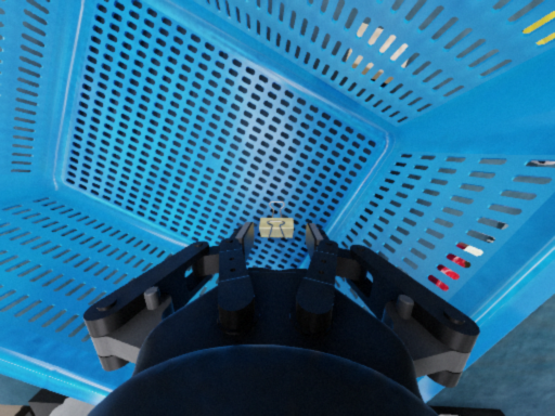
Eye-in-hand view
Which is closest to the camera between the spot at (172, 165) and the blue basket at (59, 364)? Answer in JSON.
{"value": "blue basket at (59, 364)"}

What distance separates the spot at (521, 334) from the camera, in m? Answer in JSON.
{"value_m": 0.199}

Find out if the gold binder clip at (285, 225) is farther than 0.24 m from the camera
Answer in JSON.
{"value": false}

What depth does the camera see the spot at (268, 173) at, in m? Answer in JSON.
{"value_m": 0.157}

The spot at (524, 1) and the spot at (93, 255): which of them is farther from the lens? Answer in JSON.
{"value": "spot at (93, 255)"}

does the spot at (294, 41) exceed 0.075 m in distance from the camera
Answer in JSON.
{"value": true}

